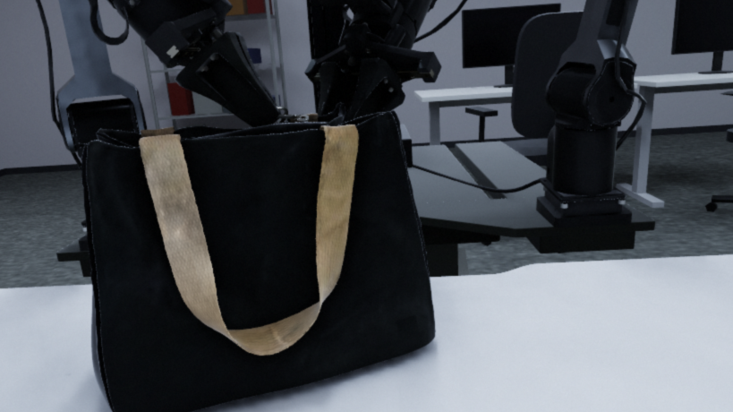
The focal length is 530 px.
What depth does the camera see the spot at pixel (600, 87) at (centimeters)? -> ~59.9 centimeters
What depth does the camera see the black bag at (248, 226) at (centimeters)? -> ~38.6 centimeters
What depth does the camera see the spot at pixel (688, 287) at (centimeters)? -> ~51.2 centimeters
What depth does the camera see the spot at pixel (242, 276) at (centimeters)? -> ~37.9 centimeters
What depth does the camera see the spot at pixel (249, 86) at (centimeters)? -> ~41.1 centimeters
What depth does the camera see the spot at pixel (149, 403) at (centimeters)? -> ~35.2 centimeters
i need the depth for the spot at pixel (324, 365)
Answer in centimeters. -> ~38.9 centimeters
